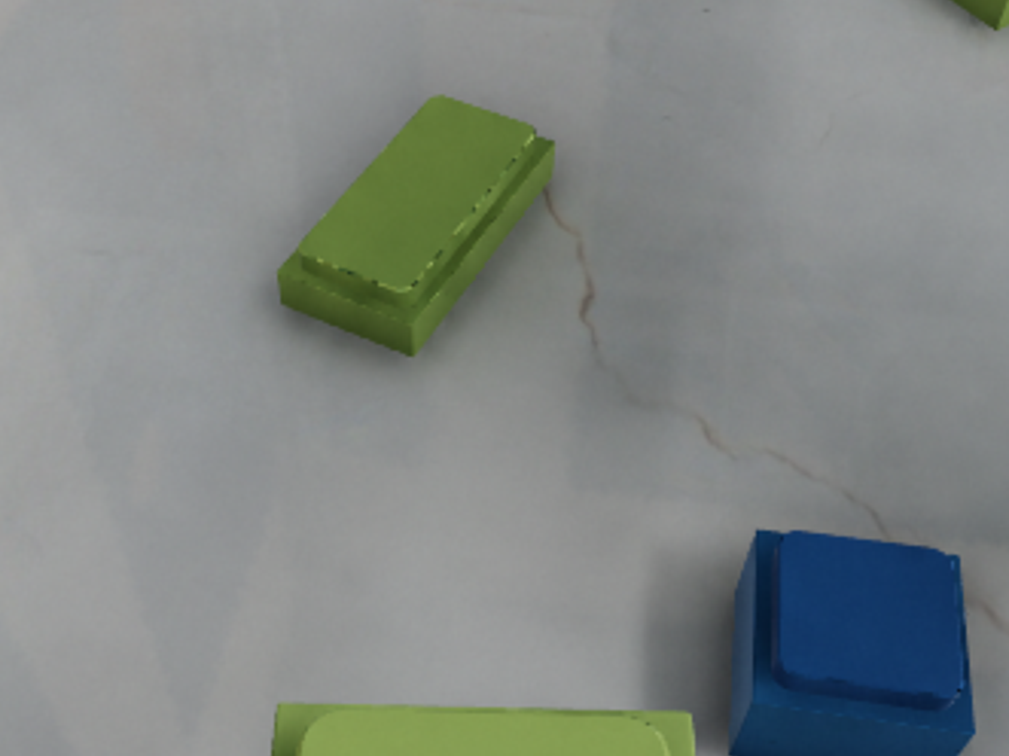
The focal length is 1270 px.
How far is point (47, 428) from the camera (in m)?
0.25
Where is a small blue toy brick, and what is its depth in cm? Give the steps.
Position in the image: (806, 696)
Opposite edges: (731, 641), (969, 672)
Span in pixels = √((969 - 731)² + (672 - 641)²) = 240 px
Actual span ≈ 3.7 cm
Depth = focal length × actual span / span in pixels = 1270 × 3.7 / 240 = 19.6 cm
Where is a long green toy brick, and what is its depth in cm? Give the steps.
Position in the image: (382, 263)
Opposite edges: (358, 177), (481, 271)
Span in pixels = √((481 - 358)² + (271 - 177)²) = 155 px
Actual span ≈ 3.2 cm
Depth = focal length × actual span / span in pixels = 1270 × 3.2 / 155 = 26.2 cm
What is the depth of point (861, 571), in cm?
19.4
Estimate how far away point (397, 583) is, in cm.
22.3
